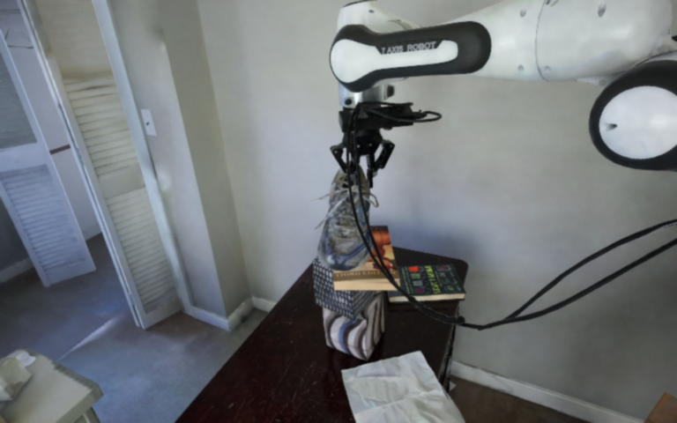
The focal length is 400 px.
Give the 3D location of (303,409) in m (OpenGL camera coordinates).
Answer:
(-0.075, -0.426, -0.855)

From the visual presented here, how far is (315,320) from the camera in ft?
3.587

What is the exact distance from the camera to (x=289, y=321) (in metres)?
1.095

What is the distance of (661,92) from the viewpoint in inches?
13.95

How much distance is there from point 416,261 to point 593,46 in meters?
0.953

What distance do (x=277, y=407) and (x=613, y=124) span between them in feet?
2.636

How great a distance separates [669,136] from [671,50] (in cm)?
11.7

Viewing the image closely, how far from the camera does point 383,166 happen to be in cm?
84.3

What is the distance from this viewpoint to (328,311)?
3.093ft

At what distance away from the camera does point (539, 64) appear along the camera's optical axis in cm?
47.5

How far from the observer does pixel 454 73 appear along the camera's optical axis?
52.1 centimetres

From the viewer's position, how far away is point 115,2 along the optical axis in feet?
5.010

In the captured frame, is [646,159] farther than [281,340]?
No

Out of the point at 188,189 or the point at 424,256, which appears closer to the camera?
the point at 424,256

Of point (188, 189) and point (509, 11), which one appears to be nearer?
point (509, 11)

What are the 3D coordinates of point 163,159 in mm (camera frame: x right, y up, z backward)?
(-794, 238, -1805)

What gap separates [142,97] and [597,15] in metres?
1.709
